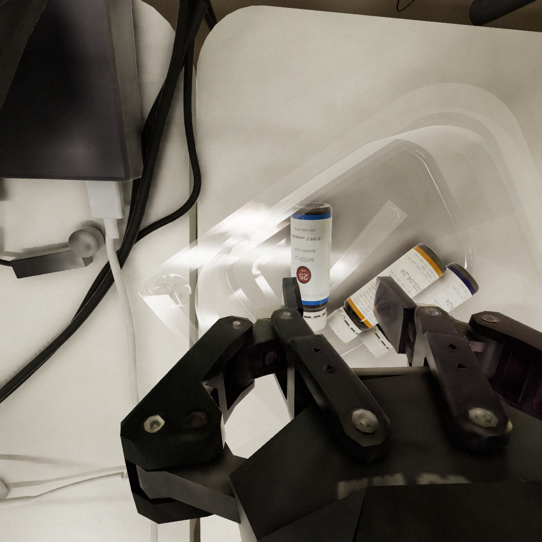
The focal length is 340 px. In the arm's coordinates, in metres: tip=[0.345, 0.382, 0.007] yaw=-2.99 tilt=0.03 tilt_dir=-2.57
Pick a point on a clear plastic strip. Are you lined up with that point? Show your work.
Clear plastic strip: at (348, 262)
Going straight down, the gripper lands at: (322, 272)
Gap right in the picture ~ 0.021 m
Gap up in the picture ~ -0.002 m
Picture right, in the arm's axes = (cos(yaw), sin(yaw)) = (cos(-2.99), sin(-2.99)) = (-0.989, -0.151)
Picture up, in the arm's axes = (-sin(yaw), cos(yaw)) = (0.151, -0.989)
Move = gap right * picture right + gap up * picture up = 0.021 * (-0.989, -0.151) + (-0.002) * (0.151, -0.989) = (-0.021, -0.001) m
New position = tip + move = (0.345, 0.382) + (-0.021, -0.001) = (0.324, 0.381) m
Distance to move = sqrt((-0.021)**2 + (-0.001)**2) = 0.021 m
Lined up (within 0.02 m)? 0.021 >= 0.02, so no
